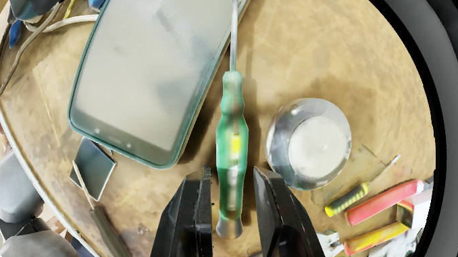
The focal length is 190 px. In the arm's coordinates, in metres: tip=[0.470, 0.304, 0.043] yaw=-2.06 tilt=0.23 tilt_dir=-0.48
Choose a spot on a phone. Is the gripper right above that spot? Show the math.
Phone: at (184, 15)
Going straight down, the gripper lands at: (230, 167)
Error right in the picture: about -0.025 m
Error up in the picture: about 0.084 m
Picture right, in the arm's axes = (cos(yaw), sin(yaw)) = (cos(-2.06), sin(-2.06)) = (-0.470, -0.883)
Picture up, in the arm's axes = (-sin(yaw), cos(yaw)) = (0.883, -0.470)
Move = error right * picture right + error up * picture up = -0.025 * (-0.470, -0.883) + 0.084 * (0.883, -0.470) = (0.086, -0.017) m
New position = tip + move = (0.470, 0.304) + (0.086, -0.017) = (0.556, 0.287) m
Length of the move = sqrt(0.086^2 + (-0.017)^2) = 0.088 m
Lined up (within 0.02 m)? 0.088 >= 0.02, so no
